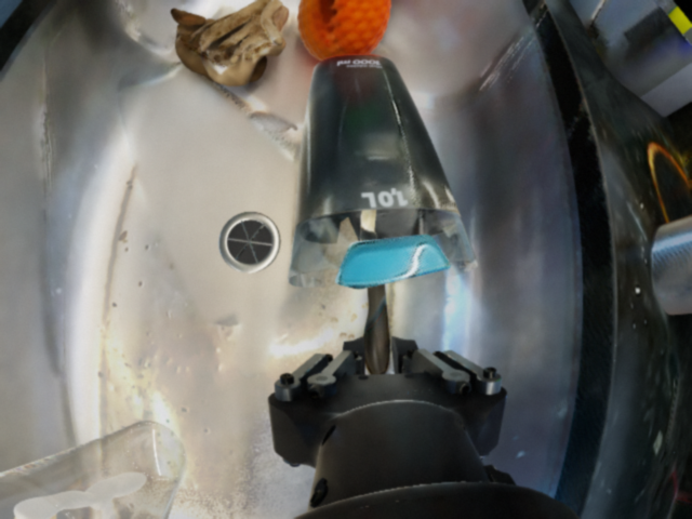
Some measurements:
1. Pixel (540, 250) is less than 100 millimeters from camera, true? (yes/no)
no
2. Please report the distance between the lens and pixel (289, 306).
roughly 227 millimeters
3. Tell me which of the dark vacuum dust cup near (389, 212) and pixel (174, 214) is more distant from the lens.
pixel (174, 214)
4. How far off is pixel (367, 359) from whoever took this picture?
roughly 219 millimeters
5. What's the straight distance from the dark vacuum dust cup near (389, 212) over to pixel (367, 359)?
roughly 106 millimeters
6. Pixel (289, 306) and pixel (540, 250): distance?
roughly 167 millimeters
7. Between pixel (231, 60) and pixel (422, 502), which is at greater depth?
pixel (231, 60)
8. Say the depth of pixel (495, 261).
roughly 200 millimeters
